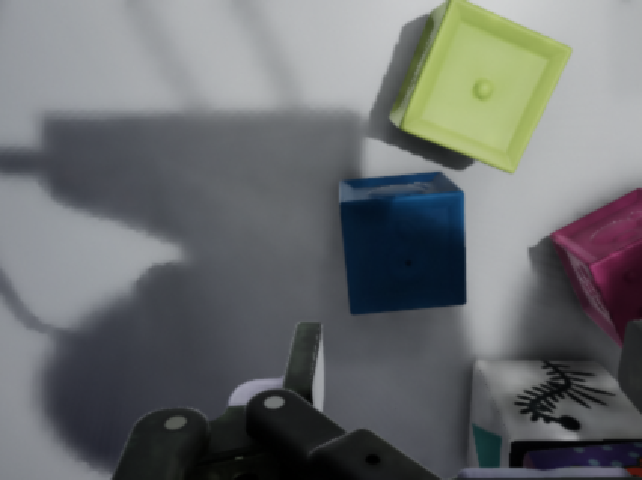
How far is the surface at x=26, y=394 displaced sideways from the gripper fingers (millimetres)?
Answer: 225 millimetres to the left.
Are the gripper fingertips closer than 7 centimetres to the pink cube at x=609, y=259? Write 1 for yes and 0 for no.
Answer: 0
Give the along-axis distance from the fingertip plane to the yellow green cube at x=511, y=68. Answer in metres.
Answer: 0.087 metres.
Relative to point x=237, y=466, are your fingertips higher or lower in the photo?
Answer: Higher.
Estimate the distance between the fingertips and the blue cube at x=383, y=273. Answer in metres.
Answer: 0.087 metres.
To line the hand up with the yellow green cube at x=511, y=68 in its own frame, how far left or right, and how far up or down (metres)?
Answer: 0.031 metres to the right; 0.074 metres up.
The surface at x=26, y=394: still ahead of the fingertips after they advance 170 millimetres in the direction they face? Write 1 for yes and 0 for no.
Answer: 0
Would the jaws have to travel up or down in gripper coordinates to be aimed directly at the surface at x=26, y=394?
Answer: Down.
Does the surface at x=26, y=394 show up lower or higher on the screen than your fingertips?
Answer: Lower.
